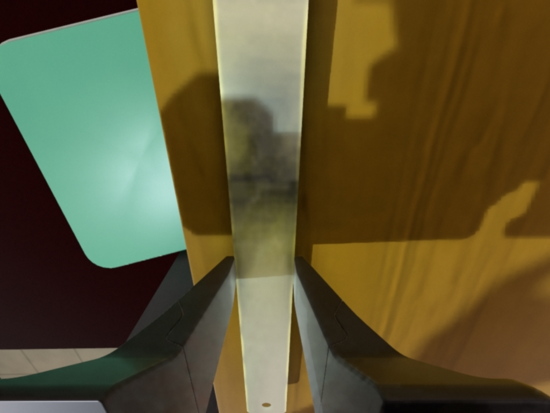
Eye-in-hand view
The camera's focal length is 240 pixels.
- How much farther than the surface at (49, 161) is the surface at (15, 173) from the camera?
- I'd say 18.7 inches.
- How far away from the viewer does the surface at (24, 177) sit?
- Somewhere near 34.8 inches.
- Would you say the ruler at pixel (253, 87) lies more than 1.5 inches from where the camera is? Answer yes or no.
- Yes
